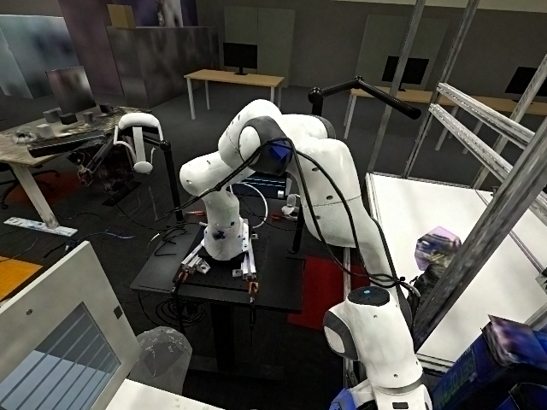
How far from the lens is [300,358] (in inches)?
58.30

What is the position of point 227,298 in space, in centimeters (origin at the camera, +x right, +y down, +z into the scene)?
(-15.6, 31.8, 87.2)

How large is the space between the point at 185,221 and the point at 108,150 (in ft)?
1.389

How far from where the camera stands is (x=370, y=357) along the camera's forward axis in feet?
1.310

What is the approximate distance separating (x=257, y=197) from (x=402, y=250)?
0.753 m

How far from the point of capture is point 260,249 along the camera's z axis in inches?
41.34

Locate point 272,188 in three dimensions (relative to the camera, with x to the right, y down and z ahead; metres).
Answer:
(-0.007, -0.095, 1.453)

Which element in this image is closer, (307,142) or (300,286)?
(307,142)

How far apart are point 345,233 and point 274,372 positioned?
1.234 m

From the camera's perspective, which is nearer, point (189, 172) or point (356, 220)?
point (356, 220)

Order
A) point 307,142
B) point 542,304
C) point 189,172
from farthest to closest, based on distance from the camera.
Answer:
point 542,304 → point 189,172 → point 307,142

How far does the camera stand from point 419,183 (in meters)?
1.707

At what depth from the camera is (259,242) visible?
3.564 ft

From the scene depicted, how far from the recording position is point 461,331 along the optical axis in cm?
87.3

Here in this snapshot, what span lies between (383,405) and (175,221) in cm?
102.2

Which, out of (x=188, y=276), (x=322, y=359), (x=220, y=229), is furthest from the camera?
(x=322, y=359)

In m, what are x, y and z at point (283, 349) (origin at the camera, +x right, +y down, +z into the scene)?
(0.058, 0.856, 1.514)

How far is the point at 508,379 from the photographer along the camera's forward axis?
1.892ft

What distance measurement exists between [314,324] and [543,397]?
4.140ft

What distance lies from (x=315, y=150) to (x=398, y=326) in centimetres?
30.6

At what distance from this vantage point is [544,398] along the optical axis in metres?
0.481

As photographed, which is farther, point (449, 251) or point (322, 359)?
point (322, 359)

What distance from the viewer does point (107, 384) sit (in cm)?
47.9
